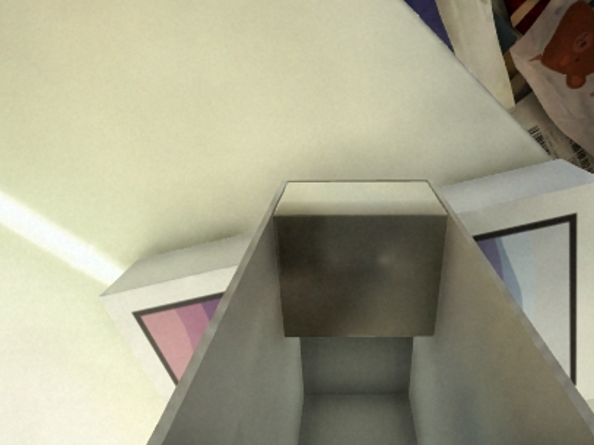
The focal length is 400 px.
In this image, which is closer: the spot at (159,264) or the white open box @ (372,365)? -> white open box @ (372,365)
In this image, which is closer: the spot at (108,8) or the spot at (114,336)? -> spot at (108,8)
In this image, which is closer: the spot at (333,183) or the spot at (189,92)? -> spot at (333,183)
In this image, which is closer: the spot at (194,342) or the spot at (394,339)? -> spot at (394,339)
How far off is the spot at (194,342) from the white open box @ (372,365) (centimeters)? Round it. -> 7
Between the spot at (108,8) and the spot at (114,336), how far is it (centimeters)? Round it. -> 14
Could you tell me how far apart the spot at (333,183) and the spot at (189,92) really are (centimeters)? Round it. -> 8
